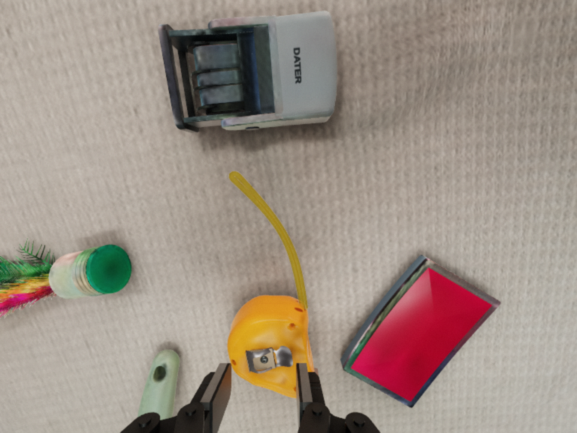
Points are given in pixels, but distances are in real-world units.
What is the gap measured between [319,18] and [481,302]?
0.239m

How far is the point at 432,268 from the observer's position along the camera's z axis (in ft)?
0.620

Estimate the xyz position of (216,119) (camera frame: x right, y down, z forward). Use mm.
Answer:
(-46, -63, 153)

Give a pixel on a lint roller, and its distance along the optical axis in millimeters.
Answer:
[166,379], 205 millimeters

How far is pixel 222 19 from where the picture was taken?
0.138 metres

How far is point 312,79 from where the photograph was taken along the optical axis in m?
0.148

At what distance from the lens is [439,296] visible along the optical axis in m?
0.192

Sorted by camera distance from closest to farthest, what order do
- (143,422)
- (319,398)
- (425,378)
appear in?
(143,422)
(319,398)
(425,378)

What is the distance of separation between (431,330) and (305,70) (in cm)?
22.0

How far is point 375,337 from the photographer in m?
0.202

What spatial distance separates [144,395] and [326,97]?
277 millimetres

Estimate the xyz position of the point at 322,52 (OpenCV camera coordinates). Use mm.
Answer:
(21, -100, 144)

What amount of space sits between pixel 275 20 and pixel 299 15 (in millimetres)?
15

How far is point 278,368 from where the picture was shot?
0.181 meters

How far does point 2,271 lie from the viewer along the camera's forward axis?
0.199 metres

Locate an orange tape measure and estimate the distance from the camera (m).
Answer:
(261,337), 0.174 m

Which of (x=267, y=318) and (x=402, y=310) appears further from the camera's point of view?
(x=402, y=310)

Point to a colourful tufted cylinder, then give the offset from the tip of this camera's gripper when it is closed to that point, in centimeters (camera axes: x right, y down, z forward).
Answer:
[91,279], offset (-12.1, -6.2, 1.4)

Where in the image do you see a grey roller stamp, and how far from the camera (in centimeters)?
(285, 74), 14.7 centimeters

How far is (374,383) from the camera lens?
0.696 ft

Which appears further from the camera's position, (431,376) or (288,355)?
(431,376)
